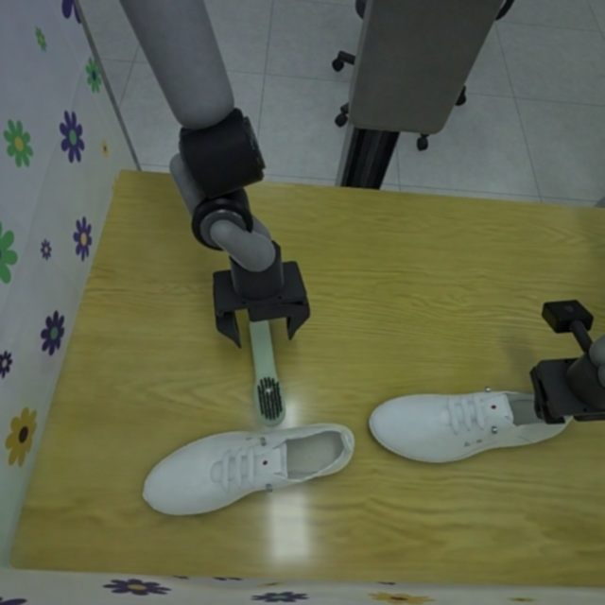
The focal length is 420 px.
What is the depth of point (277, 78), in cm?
196.8
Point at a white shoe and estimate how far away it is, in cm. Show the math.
Location: (185, 485)
Opposite edges: (142, 494), (350, 430)
Span in the image = √((350 - 142)² + (494 - 430)²) = 218 px
True span ≈ 25.9 cm
Distance from the camera = focal length · true span / span in the image = 420 · 25.9 / 218 = 49.9 cm
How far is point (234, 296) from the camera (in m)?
0.473
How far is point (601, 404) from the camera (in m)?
0.449
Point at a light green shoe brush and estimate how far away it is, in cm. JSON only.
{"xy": [263, 350], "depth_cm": 60.8}
